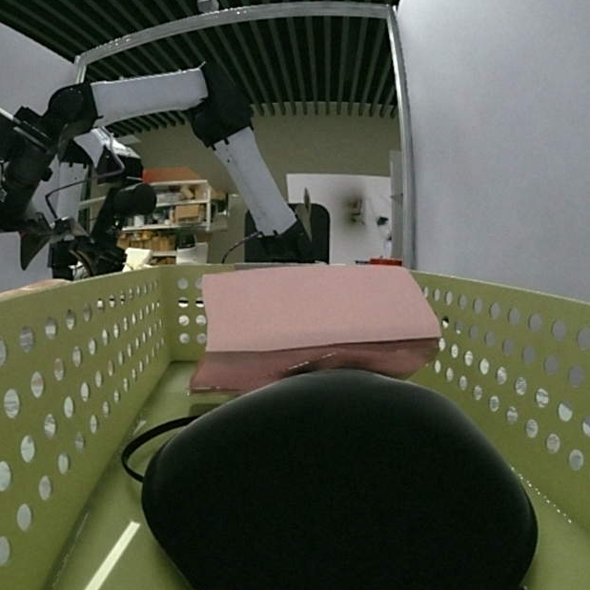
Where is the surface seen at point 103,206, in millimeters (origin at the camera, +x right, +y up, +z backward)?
(-347, 169, -498)

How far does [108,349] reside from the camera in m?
0.134

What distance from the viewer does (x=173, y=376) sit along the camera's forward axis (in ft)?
0.744

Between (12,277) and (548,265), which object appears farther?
(12,277)

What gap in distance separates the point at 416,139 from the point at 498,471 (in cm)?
90.3

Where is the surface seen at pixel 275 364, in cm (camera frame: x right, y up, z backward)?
(-0.9, -3.2, -14.3)

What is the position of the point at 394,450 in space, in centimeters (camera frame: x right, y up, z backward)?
(2.8, -4.2, -7.7)

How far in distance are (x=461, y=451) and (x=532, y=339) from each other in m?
0.077

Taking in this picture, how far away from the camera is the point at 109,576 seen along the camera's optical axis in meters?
0.057

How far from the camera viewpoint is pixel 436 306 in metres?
0.205

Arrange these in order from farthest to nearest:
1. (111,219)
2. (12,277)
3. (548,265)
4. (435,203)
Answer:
1. (12,277)
2. (435,203)
3. (111,219)
4. (548,265)

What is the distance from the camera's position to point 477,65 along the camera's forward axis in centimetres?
36.9

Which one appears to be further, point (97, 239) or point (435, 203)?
point (435, 203)

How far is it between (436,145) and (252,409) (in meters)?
0.733

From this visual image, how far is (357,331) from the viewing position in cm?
14.6

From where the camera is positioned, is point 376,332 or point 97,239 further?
point 97,239

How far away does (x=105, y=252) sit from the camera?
493 mm

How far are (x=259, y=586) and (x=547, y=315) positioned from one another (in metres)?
0.145

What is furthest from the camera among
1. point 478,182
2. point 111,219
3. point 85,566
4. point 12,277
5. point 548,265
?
point 12,277

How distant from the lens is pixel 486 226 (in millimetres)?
428

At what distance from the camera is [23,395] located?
6.6 cm

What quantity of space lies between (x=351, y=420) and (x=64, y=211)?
32.22 inches

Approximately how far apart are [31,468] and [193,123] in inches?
21.67
